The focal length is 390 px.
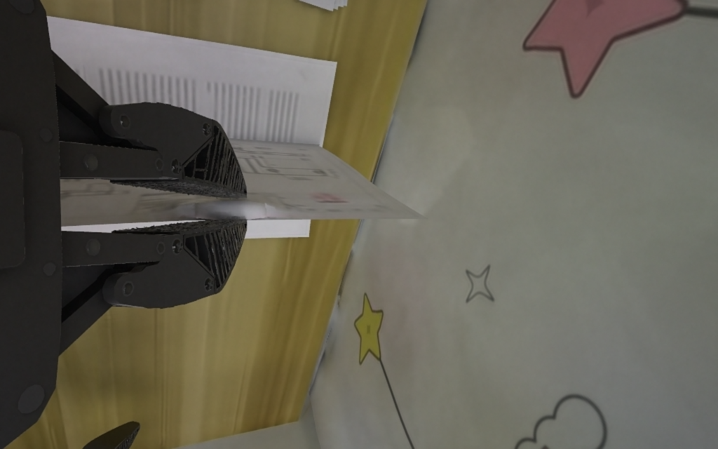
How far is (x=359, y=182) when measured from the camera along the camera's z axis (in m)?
0.320

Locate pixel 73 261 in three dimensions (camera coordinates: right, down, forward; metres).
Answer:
(-0.066, 0.009, 0.090)

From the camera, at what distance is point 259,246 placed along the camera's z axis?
0.486 metres

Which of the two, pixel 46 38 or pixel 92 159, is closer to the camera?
pixel 46 38

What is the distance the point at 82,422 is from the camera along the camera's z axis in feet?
1.762

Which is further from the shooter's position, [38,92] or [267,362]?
[267,362]

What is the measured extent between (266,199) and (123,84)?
20.1cm

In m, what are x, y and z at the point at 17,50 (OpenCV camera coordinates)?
(-0.056, -0.028, 0.064)

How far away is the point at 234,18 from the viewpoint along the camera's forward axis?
0.341 metres

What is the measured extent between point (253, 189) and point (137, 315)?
0.319m

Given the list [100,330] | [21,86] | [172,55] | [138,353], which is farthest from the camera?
[138,353]

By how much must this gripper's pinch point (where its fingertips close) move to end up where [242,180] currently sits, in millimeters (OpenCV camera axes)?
(6, -13, -13)

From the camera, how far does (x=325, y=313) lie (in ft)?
1.984

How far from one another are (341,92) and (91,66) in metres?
0.222

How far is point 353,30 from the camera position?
1.265 feet

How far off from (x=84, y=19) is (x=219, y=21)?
100 mm

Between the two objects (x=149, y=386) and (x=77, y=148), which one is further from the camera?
(x=149, y=386)

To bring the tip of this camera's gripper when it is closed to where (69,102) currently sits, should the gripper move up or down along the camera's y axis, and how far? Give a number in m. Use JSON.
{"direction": "up", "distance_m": 0.022}

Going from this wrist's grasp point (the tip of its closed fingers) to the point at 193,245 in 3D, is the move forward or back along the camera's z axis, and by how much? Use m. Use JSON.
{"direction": "back", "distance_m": 0.062}

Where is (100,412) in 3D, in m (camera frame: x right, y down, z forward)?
(-0.357, 0.260, 0.540)

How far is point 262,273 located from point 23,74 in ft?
1.516

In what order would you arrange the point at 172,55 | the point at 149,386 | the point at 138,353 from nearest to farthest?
the point at 172,55 < the point at 138,353 < the point at 149,386

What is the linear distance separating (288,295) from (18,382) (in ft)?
1.624

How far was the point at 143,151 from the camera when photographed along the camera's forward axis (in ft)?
0.370

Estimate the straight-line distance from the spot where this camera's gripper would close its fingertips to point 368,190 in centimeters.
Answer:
12.6

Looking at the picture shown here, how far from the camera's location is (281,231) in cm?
48.2

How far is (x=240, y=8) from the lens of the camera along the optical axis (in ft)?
1.111
